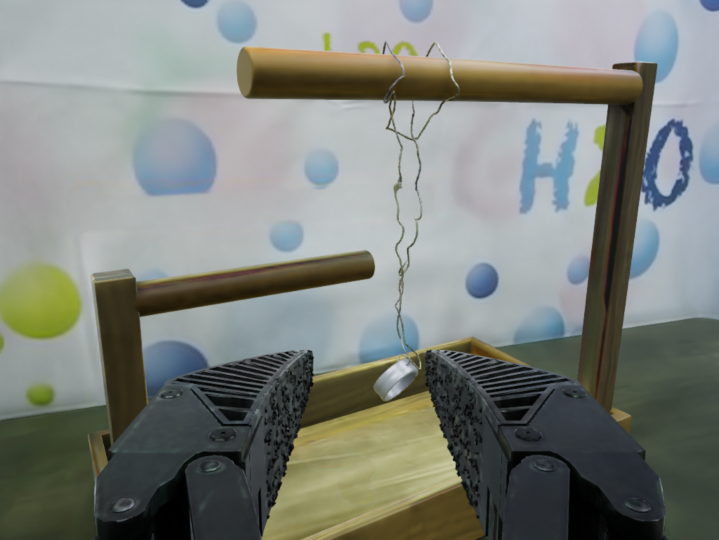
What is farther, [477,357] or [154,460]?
[477,357]

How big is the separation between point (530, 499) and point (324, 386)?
1.096 feet

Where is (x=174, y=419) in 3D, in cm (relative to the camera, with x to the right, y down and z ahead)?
(-3.7, 3.0, 11.3)

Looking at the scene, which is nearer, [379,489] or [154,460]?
[154,460]

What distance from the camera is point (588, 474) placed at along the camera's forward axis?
93 mm

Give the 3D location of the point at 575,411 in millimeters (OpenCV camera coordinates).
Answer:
(44, 29, 117)

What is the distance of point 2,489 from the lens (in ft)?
1.160

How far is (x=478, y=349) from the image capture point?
47.0 cm

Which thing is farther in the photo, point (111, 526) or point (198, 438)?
point (198, 438)

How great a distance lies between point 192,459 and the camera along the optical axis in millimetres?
99

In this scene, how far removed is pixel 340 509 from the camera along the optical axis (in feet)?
1.076

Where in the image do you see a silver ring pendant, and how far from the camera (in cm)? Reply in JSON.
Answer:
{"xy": [390, 377], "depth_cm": 26.4}

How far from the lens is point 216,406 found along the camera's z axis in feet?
0.390

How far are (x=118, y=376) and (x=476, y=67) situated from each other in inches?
8.28

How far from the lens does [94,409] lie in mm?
447

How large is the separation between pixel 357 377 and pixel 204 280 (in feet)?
0.610

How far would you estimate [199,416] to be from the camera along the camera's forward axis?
115 millimetres
